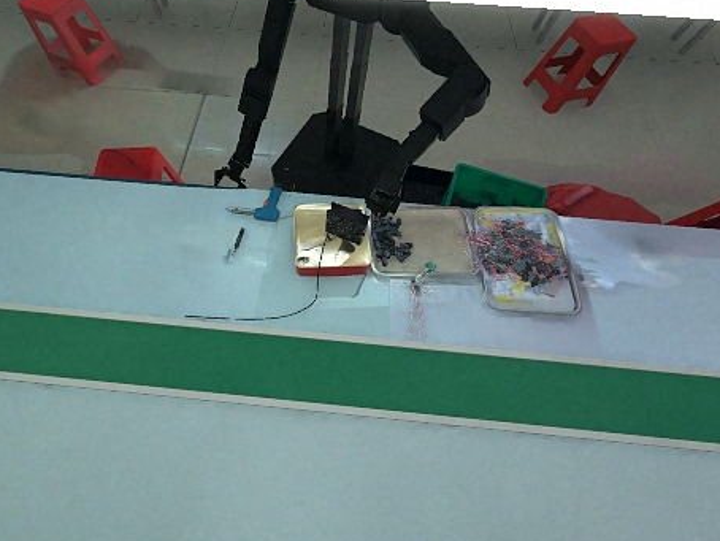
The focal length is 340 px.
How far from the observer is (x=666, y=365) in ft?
3.658

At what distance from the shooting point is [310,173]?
1831mm

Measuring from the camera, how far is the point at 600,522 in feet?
3.085

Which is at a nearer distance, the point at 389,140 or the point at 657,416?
the point at 657,416

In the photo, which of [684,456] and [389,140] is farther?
[389,140]

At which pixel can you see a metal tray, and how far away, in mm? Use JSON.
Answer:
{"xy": [549, 227], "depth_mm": 1246}

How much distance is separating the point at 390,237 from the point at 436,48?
549mm

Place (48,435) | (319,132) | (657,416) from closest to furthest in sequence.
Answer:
1. (48,435)
2. (657,416)
3. (319,132)

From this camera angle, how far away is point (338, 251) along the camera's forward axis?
1048 mm

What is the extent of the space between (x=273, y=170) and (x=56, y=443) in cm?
146.3

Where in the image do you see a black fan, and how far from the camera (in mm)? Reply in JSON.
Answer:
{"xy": [338, 218], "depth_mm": 963}

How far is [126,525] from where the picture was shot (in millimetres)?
755

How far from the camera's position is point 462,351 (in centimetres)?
103.6

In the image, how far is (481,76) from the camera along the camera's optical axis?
0.881 meters

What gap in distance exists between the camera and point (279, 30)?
3.639 ft

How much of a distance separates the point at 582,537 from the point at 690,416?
18.09 inches

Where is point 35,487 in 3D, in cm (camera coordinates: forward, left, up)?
(74.5, 80.2, -53.0)

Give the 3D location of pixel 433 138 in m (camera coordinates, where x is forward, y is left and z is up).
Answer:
(0.940, -0.184, 0.364)

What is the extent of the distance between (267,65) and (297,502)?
142.3 cm
